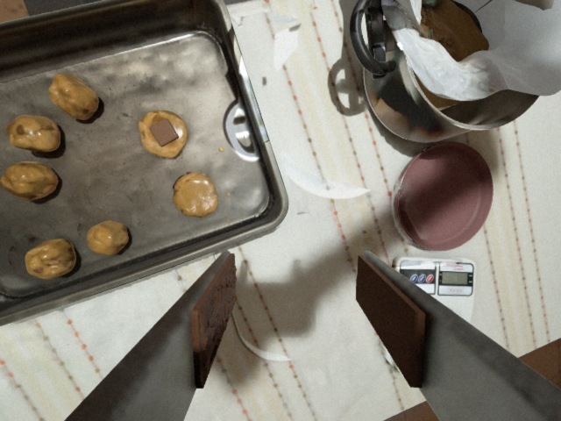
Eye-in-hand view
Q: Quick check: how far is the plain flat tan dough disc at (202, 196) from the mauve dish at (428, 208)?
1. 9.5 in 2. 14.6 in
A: 2. 14.6 in
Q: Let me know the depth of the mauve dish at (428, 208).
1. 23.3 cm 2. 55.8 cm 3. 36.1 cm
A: 3. 36.1 cm
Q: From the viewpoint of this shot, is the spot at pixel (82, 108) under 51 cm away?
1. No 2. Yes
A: 2. Yes
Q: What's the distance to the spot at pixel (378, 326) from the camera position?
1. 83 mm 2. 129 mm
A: 1. 83 mm
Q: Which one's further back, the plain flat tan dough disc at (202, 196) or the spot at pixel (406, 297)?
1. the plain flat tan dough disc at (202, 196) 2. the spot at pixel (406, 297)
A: 1. the plain flat tan dough disc at (202, 196)
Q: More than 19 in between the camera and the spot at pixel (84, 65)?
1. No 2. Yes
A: 1. No
